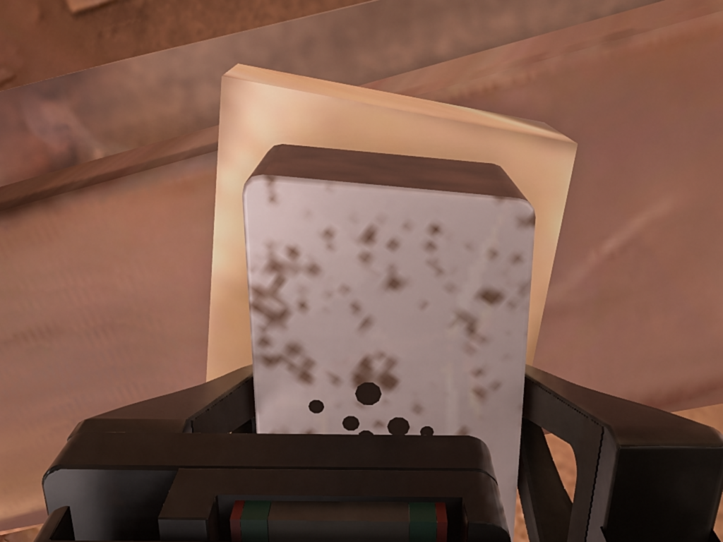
point <236, 440> distance from lens - 0.114 metres
distance camera to point <70, 443> - 0.114 metres
d(point <45, 291>, point <194, 442>) - 0.158 metres
point <236, 440> / point <395, 193> distance - 0.061 metres
point <395, 193> vs point <45, 291> nearer - point <395, 193>
